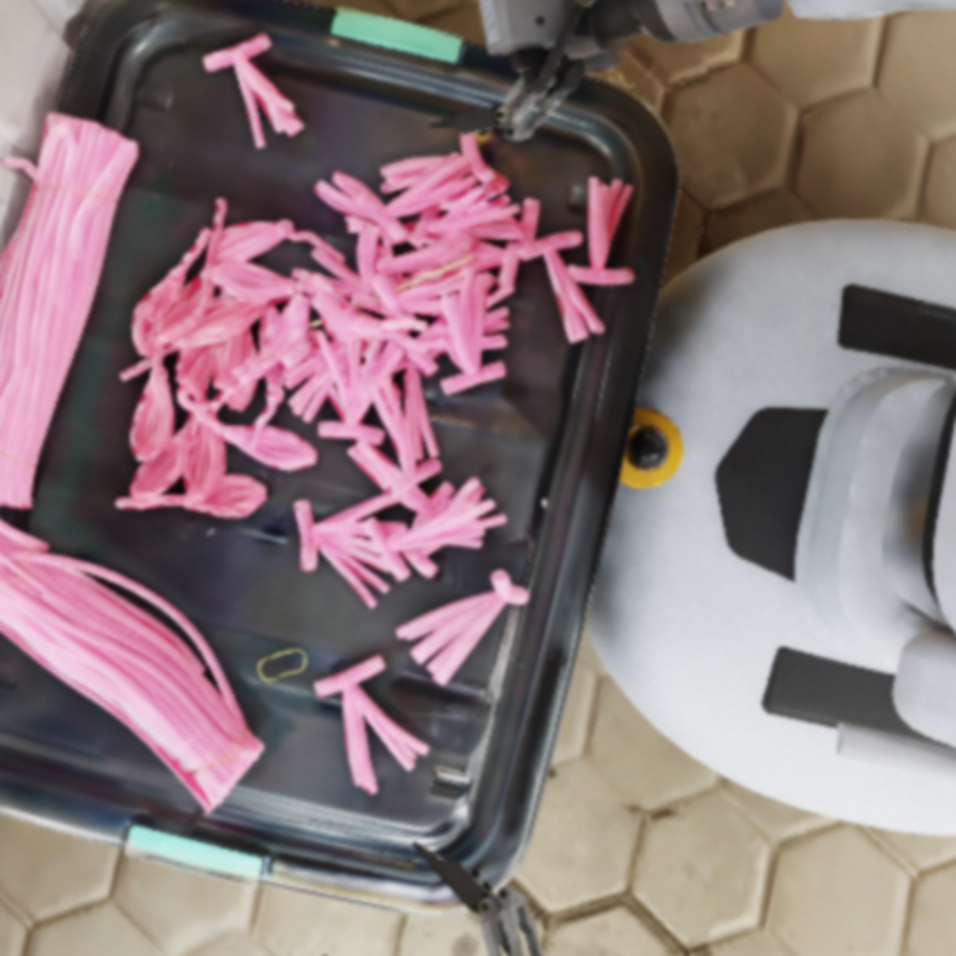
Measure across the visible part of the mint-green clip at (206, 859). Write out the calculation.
True size ≈ 10.4 cm
Edges: (127, 839), (259, 873)
Size in pixels = sqrt((259 - 127)^2 + (873 - 839)^2) = 136 px
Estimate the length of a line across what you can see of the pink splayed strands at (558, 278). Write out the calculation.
True size ≈ 8.8 cm
Edges: (548, 235), (574, 342)
Size in pixels = sqrt((574 - 548)^2 + (342 - 235)^2) = 110 px
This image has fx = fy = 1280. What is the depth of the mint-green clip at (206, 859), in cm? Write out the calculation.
Distance from the camera = focal length * true size / size in pixels = 1280 * 10.4 / 136 = 97.9 cm
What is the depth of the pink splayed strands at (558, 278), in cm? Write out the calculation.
Distance from the camera = focal length * true size / size in pixels = 1280 * 8.8 / 110 = 102.4 cm
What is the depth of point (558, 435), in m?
1.031
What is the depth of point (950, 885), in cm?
139.6
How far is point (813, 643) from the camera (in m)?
1.140
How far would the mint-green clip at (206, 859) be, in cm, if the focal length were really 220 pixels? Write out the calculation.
Distance from the camera = focal length * true size / size in pixels = 220 * 10.4 / 136 = 16.8 cm
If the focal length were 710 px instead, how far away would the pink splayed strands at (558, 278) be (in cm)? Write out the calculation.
Distance from the camera = focal length * true size / size in pixels = 710 * 8.8 / 110 = 56.8 cm
